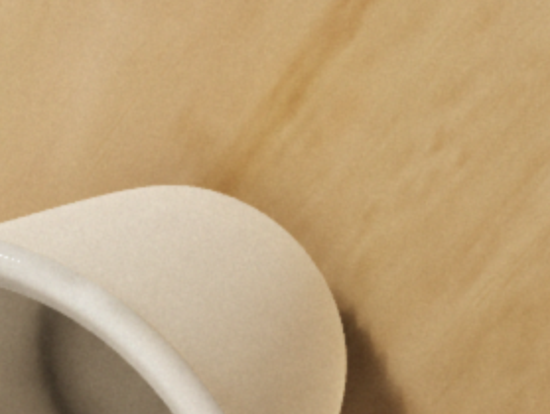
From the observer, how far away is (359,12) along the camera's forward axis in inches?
7.49

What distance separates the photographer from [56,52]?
0.205 metres

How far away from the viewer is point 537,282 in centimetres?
19.1

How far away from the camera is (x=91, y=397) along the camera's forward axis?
191mm

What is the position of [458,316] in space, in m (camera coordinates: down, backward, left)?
(0.023, -0.195, -0.038)

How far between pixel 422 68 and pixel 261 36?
0.034 m

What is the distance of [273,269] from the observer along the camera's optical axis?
14.9cm

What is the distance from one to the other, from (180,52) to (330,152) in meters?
0.039

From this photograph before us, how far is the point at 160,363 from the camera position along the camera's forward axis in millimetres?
89

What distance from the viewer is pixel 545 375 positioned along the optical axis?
0.194 metres

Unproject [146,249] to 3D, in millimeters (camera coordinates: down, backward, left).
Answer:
(6, -120, 17)

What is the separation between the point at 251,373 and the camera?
11.2 cm

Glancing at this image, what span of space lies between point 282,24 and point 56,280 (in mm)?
115

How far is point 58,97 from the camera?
206 mm

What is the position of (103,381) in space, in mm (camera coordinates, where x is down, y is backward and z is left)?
(37, -190, 36)
